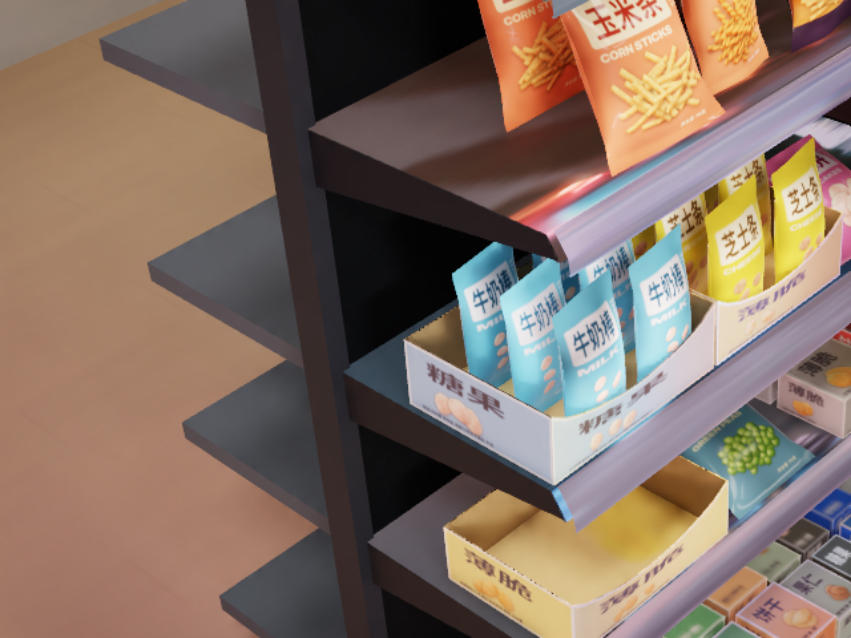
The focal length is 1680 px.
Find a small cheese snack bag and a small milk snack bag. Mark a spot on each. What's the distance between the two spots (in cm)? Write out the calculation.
Small cheese snack bag: pixel (742, 218), depth: about 196.6 cm
Small milk snack bag: pixel (583, 336), depth: about 181.7 cm
Gap across the image: about 24.3 cm
Depth gap = 196.6 - 181.7 = 14.9 cm
Distance = sqrt(gap across the image^2 + depth gap^2) = sqrt(24.3^2 + 14.9^2) = 28.5 cm
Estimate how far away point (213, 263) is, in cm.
229.2
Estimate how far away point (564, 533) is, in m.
2.193
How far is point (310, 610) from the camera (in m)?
2.619
